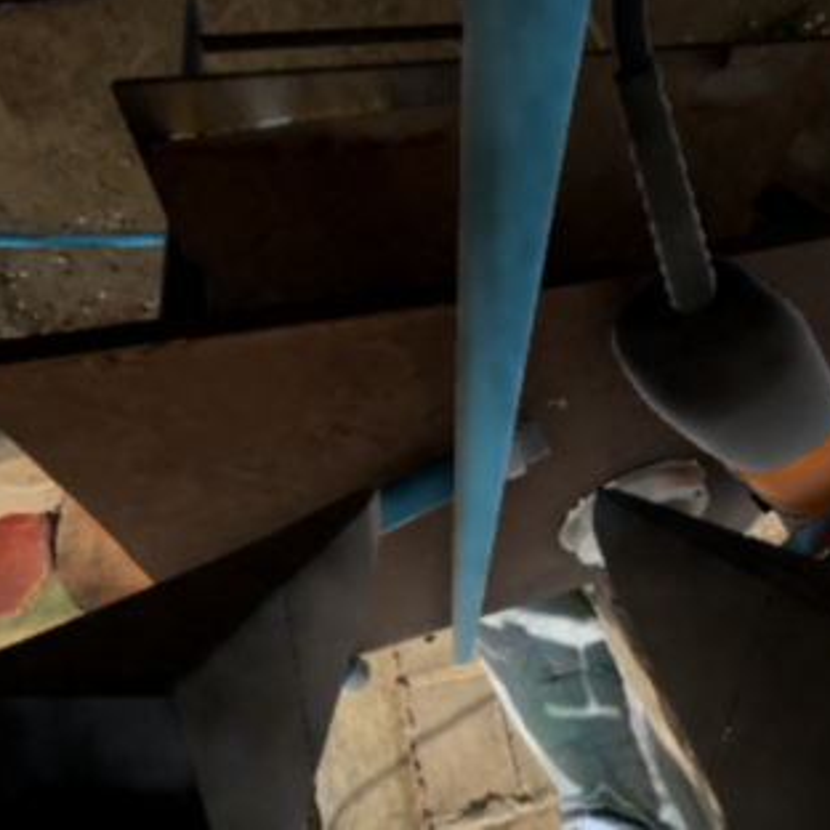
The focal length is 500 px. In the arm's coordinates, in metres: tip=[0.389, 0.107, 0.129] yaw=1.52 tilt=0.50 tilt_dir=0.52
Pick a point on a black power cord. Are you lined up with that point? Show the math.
Black power cord: pixel (623, 1)
Spot straight below the gripper: (346, 163)
Offset right in the picture ≈ 0.051 m
Offset up in the picture ≈ 0.079 m
Picture right, in the arm's axes = (cos(yaw), sin(yaw)) = (cos(1.52), sin(1.52)) = (0.051, 0.999)
Picture up, in the arm's axes = (-sin(yaw), cos(yaw)) = (-0.999, 0.051)
Move = offset right × picture right + offset up × picture up = 0.051 × (0.051, 0.999) + 0.079 × (-0.999, 0.051) = (-0.076, 0.055) m
Target = tip + move = (0.389, 0.107) + (-0.076, 0.055) = (0.313, 0.162) m
Length of the move = √((-0.076)² + 0.055²) = 0.094 m
Lined up (within 0.02 m)? 0.094 ≥ 0.02, so no
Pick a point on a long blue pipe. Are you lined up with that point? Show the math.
Long blue pipe: pixel (493, 299)
Spot straight below the gripper: (346, 163)
Offset right in the picture ≈ 0.013 m
Offset up in the picture ≈ 0.030 m, after correcting for the viewing angle (in raw pixels, the point is below the landing spot)
Picture right, in the arm's axes = (cos(yaw), sin(yaw)) = (cos(1.52), sin(1.52)) = (0.051, 0.999)
Picture up, in the arm's axes = (-sin(yaw), cos(yaw)) = (-0.999, 0.051)
Move = offset right × picture right + offset up × picture up = 0.013 × (0.051, 0.999) + 0.030 × (-0.999, 0.051) = (-0.029, 0.015) m
Target = tip + move = (0.389, 0.107) + (-0.029, 0.015) = (0.360, 0.122) m
Length of the move = √((-0.029)² + 0.015²) = 0.033 m
Lined up (within 0.02 m)? 0.033 ≥ 0.02, so no
